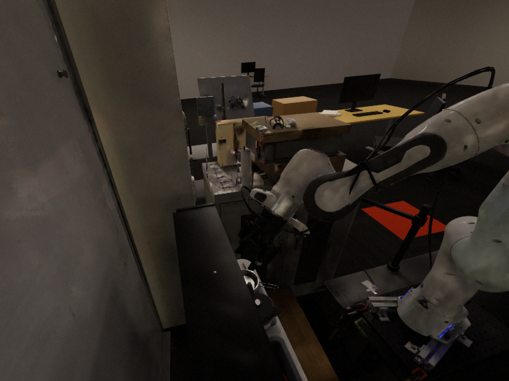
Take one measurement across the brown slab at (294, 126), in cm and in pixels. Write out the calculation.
True size ≈ 49.3 cm
Edge pixels: (247, 131), (345, 122)
Apparent size = sqrt((345 - 247)^2 + (131 - 122)^2) = 98 px
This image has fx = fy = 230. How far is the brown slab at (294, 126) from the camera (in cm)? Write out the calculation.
Distance from the camera = focal length * true size / apparent size = 230 * 49.3 / 98 = 115.7 cm
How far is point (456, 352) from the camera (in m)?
0.78
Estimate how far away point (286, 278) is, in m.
1.74
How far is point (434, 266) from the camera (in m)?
0.72
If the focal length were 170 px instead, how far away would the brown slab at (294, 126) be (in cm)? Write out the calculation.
Distance from the camera = focal length * true size / apparent size = 170 * 49.3 / 98 = 85.5 cm
